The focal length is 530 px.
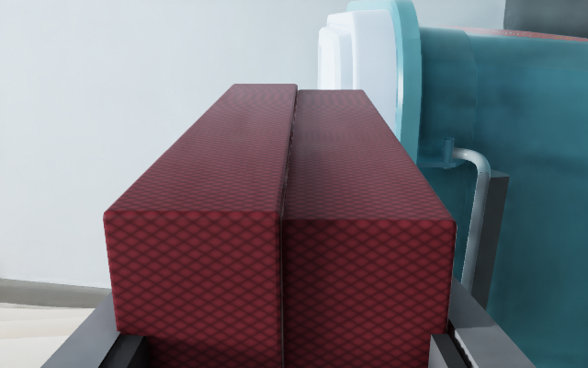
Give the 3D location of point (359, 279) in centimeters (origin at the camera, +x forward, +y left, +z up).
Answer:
(6.0, -0.7, -1.1)

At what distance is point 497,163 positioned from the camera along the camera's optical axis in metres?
0.209

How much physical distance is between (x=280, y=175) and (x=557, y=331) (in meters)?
0.213

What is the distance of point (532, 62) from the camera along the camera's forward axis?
20.5 centimetres

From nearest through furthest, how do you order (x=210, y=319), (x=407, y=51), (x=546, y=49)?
(x=210, y=319), (x=407, y=51), (x=546, y=49)

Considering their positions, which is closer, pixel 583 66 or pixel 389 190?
pixel 389 190

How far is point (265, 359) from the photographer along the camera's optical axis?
6.2cm

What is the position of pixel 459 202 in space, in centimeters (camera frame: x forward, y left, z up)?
(21.2, -6.7, -0.8)

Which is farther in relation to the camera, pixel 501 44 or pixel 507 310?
pixel 507 310

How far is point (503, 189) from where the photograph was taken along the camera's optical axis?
175mm

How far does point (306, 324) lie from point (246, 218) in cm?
1.5

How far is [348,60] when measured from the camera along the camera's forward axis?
8.07 inches

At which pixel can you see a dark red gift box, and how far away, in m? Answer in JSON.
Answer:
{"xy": [273, 201], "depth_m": 0.060}

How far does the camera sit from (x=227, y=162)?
75mm

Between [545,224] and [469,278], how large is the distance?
2.27 inches

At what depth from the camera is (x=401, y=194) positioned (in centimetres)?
6.6

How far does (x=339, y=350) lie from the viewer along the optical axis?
2.48 inches
